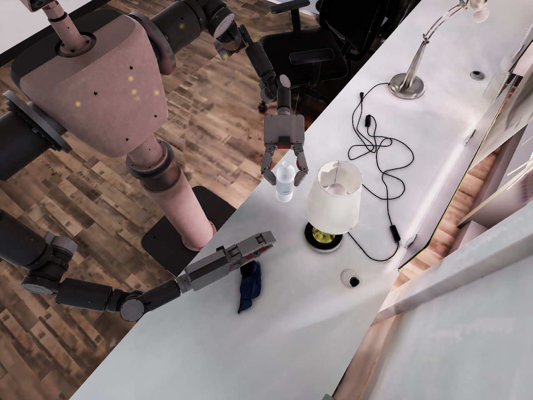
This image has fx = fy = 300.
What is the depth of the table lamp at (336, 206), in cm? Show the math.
Actual size ≈ 15.7 cm
Edges: (304, 203), (359, 209)
Apparent size = √((359 - 304)² + (209 - 203)²) = 55 px
Distance from the camera = focal length × actual size / apparent size = 300 × 15.7 / 55 = 85.6 cm
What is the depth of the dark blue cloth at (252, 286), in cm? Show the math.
Actual size ≈ 6.8 cm
Edges: (240, 286), (261, 287)
Apparent size = √((261 - 240)² + (287 - 286)²) = 21 px
Distance from the camera = focal length × actual size / apparent size = 300 × 6.8 / 21 = 97.1 cm
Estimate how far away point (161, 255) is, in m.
1.60
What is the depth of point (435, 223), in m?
0.84
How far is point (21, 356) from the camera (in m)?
1.64
